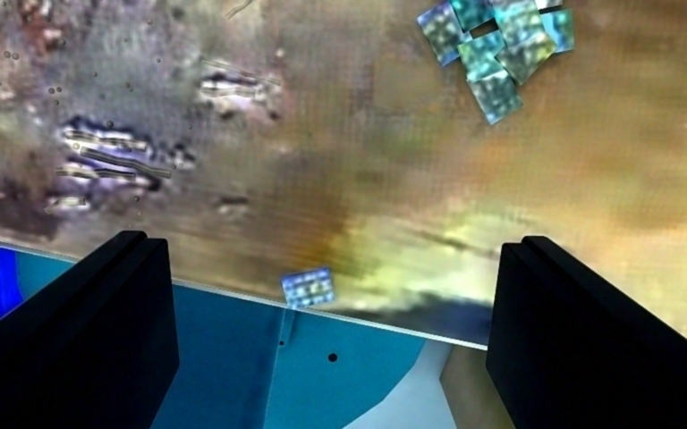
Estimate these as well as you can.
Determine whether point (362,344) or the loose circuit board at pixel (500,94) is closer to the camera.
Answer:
loose circuit board at pixel (500,94)
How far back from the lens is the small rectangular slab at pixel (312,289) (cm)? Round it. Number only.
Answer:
10
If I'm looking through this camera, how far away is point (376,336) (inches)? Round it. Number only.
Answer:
26
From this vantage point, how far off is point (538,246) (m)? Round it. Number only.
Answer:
0.07
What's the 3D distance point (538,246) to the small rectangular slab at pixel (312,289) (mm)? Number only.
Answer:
48
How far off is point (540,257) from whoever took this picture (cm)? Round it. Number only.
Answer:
7
